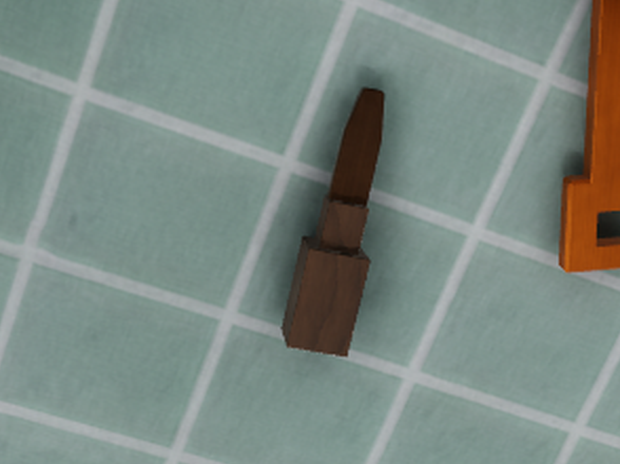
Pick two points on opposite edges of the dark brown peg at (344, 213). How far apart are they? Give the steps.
Actual span ≈ 5.9 cm
Endpoints: (311, 352), (374, 88)
Span in the image = √((374 − 311)² + (352 − 88)²) = 271 px
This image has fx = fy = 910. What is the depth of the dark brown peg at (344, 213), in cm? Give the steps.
Depth = focal length × actual span ÷ span in the image = 910 × 5.9 ÷ 271 = 19.8 cm
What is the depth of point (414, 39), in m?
0.198
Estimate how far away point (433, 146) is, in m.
0.206
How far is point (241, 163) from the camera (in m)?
0.203
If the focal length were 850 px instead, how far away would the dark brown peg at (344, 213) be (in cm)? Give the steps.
Depth = focal length × actual span ÷ span in the image = 850 × 5.9 ÷ 271 = 18.5 cm
